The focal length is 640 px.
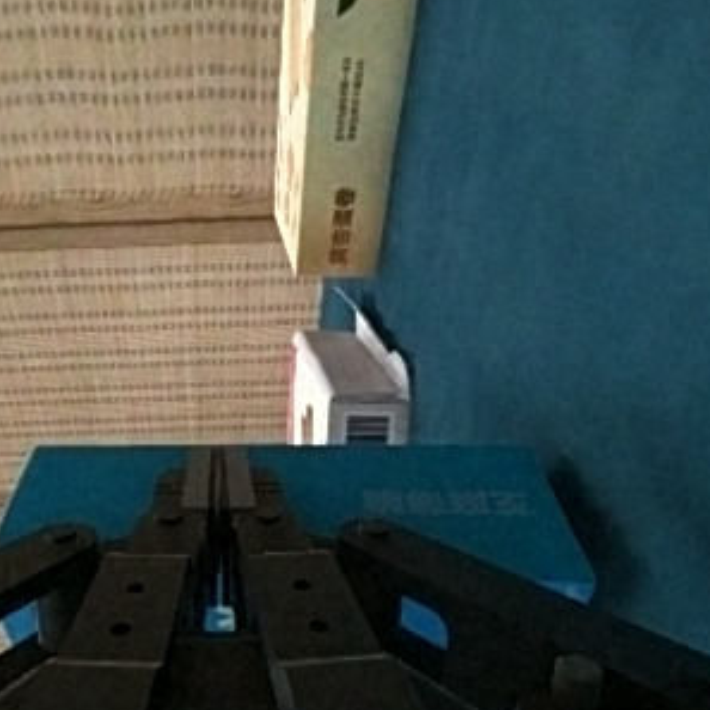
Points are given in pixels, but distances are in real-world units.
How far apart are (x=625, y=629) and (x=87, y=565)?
0.258ft

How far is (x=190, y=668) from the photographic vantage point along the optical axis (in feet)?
0.23

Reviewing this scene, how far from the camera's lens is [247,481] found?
0.13 meters

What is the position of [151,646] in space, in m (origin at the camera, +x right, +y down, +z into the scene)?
(-0.023, 0.033, 0.065)

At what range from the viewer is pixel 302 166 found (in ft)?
1.05

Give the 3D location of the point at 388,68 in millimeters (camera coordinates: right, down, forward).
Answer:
(10, -122, 308)

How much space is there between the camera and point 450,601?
0.302 ft

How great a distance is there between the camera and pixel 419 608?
0.15 metres

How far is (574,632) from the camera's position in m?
0.09

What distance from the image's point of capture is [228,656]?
0.07m

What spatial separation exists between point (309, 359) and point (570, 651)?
26.6 centimetres

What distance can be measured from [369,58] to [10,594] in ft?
0.92

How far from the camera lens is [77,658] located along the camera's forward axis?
61mm

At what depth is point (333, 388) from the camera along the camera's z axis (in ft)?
0.98

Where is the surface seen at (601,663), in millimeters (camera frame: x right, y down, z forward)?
(29, 38, 79)

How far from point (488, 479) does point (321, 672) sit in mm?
119
